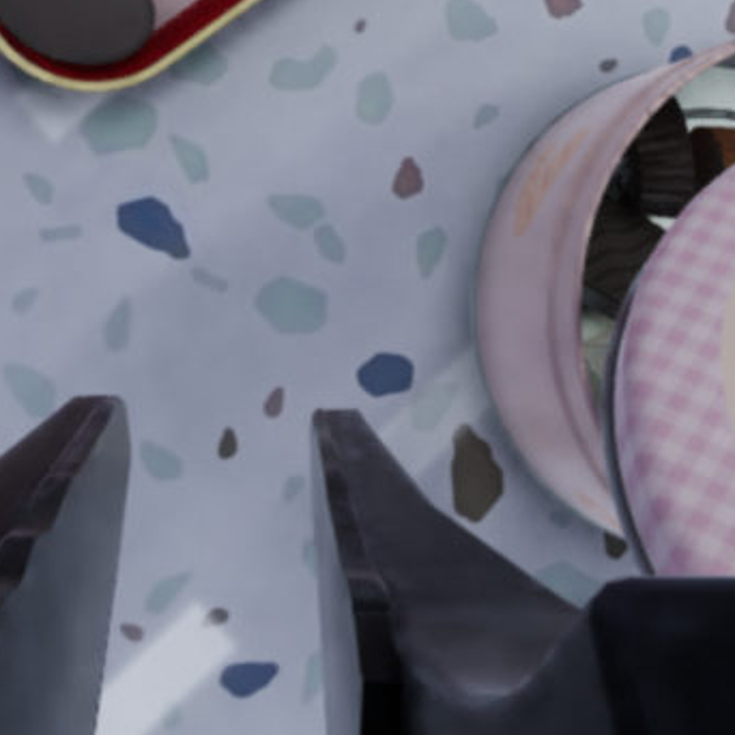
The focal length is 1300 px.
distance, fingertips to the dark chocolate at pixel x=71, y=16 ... 196mm
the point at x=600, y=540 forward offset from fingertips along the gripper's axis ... 99mm
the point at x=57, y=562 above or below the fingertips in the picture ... below
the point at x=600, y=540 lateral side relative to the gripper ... right
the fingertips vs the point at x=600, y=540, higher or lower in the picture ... higher
